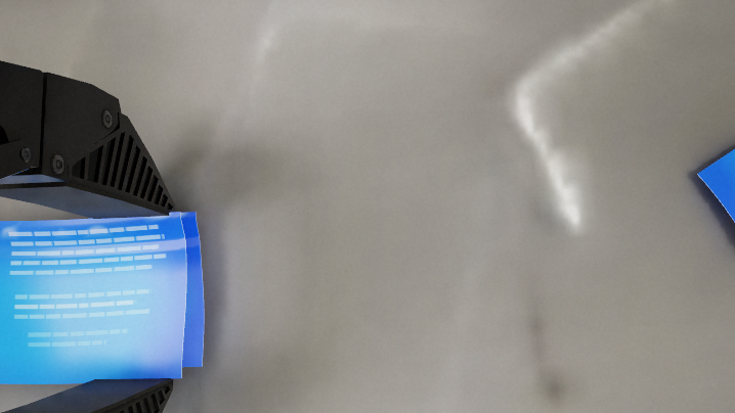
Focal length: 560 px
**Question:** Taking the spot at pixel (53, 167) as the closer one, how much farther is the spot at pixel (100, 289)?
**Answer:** Roughly 6.5 centimeters.

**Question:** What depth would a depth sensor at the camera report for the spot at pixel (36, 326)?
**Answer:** Roughly 19.3 centimeters.

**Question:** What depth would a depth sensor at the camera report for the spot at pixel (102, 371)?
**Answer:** Roughly 19.1 centimeters.

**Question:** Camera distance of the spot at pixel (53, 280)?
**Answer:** Roughly 19.5 centimeters.

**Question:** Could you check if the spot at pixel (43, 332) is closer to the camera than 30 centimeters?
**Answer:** Yes.

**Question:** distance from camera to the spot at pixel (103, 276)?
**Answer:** Roughly 19.4 centimeters.

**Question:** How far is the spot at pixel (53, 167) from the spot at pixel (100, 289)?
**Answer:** Roughly 7.8 centimeters.

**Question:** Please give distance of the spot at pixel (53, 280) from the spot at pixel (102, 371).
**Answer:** Roughly 3.6 centimeters.

